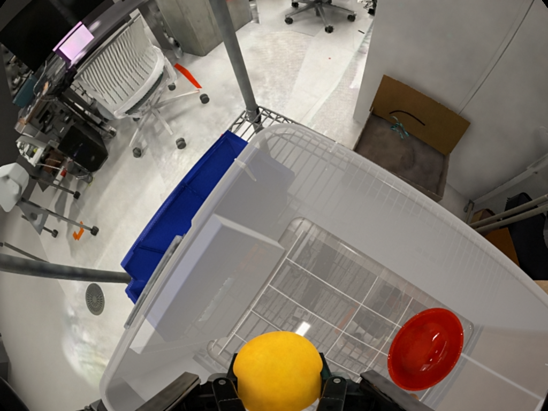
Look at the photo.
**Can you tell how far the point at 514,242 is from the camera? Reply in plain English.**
The scene depth at the point at 514,242 is 21.2 inches.

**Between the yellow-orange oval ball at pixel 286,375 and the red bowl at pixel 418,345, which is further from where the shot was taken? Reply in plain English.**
Of the red bowl at pixel 418,345 and the yellow-orange oval ball at pixel 286,375, the more distant from the viewpoint is the red bowl.

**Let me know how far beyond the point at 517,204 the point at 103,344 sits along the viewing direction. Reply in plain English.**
How much farther the point at 103,344 is than the point at 517,204 from the camera: 20.1 inches.

